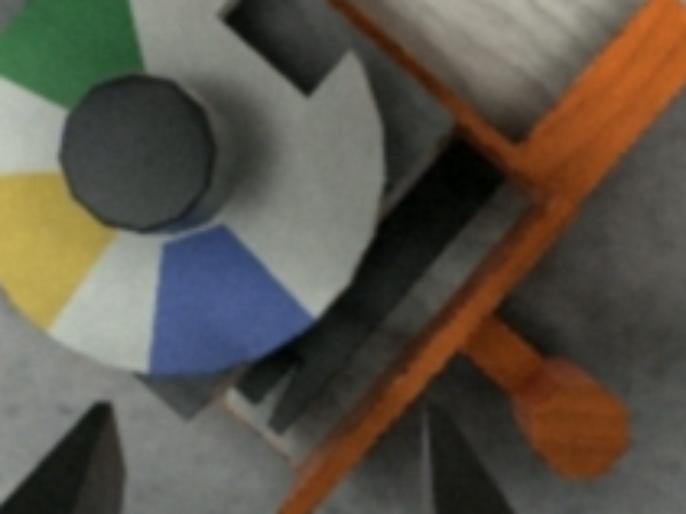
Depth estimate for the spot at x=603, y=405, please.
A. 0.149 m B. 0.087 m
A.
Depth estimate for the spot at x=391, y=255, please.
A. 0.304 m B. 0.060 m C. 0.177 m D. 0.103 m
C.
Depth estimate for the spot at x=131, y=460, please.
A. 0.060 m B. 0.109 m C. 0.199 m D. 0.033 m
C.
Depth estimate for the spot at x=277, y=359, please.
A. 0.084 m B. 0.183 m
B.
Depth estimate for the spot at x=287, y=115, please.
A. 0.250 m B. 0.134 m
B.
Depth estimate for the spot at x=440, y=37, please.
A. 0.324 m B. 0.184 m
B.
